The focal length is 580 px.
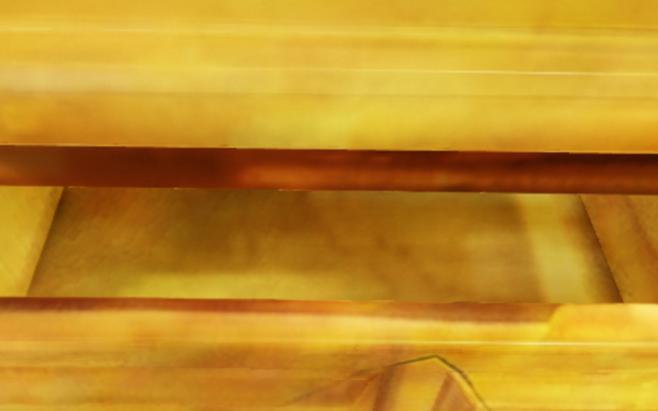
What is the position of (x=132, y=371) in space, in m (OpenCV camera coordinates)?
(-0.047, 0.040, 0.132)

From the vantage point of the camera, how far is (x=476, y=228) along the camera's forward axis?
0.33 metres

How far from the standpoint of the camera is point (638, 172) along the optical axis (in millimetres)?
169

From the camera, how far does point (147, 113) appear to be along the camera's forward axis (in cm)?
12.6

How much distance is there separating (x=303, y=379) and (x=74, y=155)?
8.7 cm

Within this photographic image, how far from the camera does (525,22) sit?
0.14 m

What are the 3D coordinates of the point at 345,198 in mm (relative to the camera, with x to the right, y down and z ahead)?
(9, -1, 344)

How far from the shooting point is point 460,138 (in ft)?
0.44

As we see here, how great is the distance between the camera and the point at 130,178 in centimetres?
16.5

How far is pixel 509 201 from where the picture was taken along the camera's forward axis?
34.8 centimetres

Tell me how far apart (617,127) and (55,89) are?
11.9 cm

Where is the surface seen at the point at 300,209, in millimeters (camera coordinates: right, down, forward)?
(-17, 5, 336)

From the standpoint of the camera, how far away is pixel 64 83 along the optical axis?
0.397ft

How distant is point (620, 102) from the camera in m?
0.13
